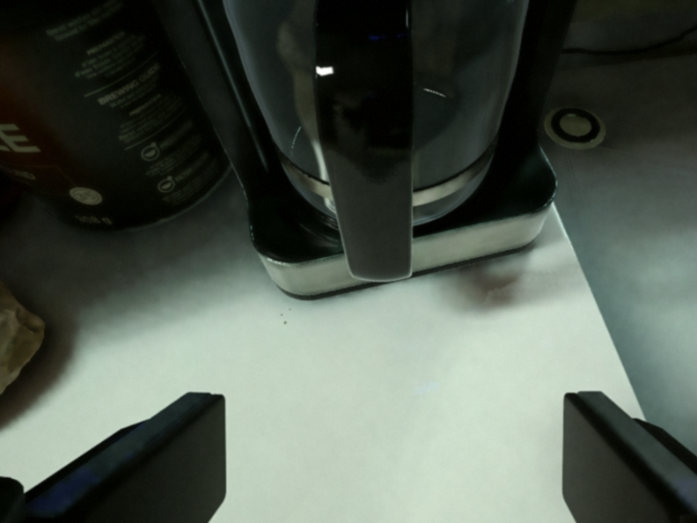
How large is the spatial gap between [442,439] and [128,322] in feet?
0.725

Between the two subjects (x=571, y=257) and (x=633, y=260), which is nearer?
(x=571, y=257)

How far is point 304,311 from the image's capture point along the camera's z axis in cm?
31.7

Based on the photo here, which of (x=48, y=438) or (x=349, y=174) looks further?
(x=48, y=438)

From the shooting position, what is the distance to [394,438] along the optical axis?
266mm

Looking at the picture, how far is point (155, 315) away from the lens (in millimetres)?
331

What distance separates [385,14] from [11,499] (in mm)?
148

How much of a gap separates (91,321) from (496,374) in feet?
0.886

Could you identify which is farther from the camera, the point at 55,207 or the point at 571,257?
the point at 55,207

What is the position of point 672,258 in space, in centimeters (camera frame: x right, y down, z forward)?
(34.8, -0.4, 43.7)

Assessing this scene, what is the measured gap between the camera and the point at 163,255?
1.168ft

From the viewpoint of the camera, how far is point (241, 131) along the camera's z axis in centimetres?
26.7

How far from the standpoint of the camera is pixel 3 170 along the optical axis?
0.337 m

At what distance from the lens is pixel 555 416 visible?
257mm

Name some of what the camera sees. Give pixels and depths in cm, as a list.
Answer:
- glass coffee pot (399,79): 13.6 cm

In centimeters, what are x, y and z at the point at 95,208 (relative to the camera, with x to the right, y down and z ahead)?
(-16.8, -3.6, 34.7)

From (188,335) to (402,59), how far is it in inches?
9.62

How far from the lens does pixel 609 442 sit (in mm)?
57
